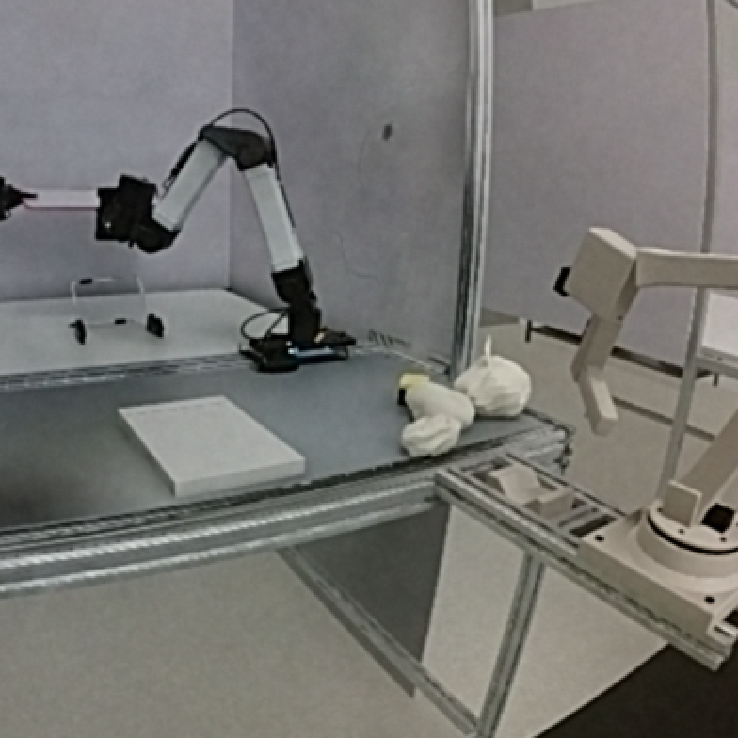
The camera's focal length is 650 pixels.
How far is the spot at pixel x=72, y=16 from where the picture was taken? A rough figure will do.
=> About 1.5 meters from the camera.
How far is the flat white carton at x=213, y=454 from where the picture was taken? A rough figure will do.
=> About 0.7 meters from the camera.
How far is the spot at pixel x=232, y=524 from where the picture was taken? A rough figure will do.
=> About 0.6 meters from the camera.
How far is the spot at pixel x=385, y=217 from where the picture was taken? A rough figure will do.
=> About 1.3 meters from the camera.
